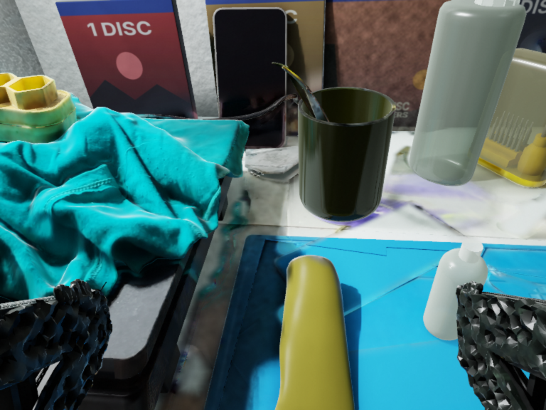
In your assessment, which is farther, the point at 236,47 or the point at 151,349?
the point at 236,47

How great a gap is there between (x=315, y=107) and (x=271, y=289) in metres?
0.145

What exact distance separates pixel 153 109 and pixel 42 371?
437 mm

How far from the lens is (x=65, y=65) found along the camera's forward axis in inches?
21.57

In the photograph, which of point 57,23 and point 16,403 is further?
point 57,23

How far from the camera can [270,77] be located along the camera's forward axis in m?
0.436

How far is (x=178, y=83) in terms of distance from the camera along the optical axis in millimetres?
451

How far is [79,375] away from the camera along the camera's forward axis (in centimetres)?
8.5

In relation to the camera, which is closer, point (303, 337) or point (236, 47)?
point (303, 337)

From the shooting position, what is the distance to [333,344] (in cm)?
23.5

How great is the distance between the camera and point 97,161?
0.797 ft

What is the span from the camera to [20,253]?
0.632 feet

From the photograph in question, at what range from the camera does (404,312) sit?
0.883 ft

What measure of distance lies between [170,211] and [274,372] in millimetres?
124

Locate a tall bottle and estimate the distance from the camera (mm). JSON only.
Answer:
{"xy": [471, 40], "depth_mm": 305}

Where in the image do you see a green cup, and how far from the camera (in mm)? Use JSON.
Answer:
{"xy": [350, 138], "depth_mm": 293}

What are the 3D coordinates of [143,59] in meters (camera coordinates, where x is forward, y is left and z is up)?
(0.438, 0.151, 0.171)

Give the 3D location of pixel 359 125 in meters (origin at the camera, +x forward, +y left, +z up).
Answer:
(0.287, -0.066, 0.061)

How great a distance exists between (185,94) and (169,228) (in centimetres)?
28.4

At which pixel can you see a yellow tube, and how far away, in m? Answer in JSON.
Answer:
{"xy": [318, 371], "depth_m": 0.221}
